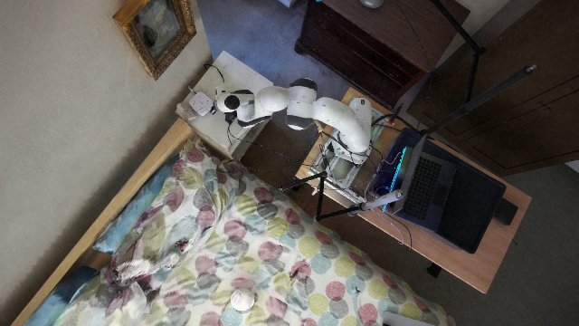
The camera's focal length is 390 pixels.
The vector from the dotted bedding located at [188, 188] to the dark rectangular tray located at [464, 208] has a length of 143 cm.
The vector from the laptop located at [414, 167] to the dresser located at [324, 9] has a length of 120 cm.
The camera sees the dresser located at [324, 9] at a depth of 235 cm.
The z-distance from the camera to the dark rectangular tray located at [464, 208] is 195 cm.
